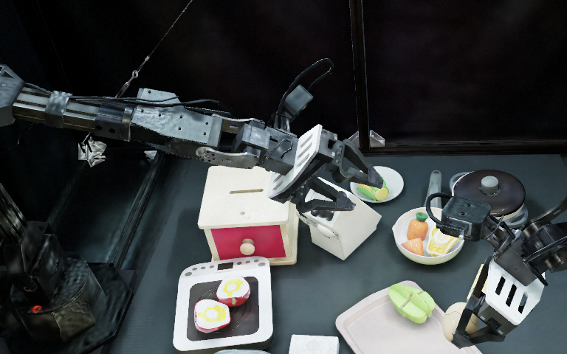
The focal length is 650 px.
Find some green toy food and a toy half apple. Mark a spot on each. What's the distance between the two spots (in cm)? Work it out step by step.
Green toy food: at (424, 307), depth ≈ 95.9 cm
Toy half apple: at (239, 289), depth ≈ 100.4 cm
Difference across the image ≈ 27.8 cm
Depth difference = 100.4 - 95.9 = 4.5 cm
Total distance = √(difference across the image² + depth difference²) = √(27.8² + 4.5²) = 28.2 cm
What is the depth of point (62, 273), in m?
1.02
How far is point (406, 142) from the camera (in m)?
1.28
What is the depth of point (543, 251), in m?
0.63
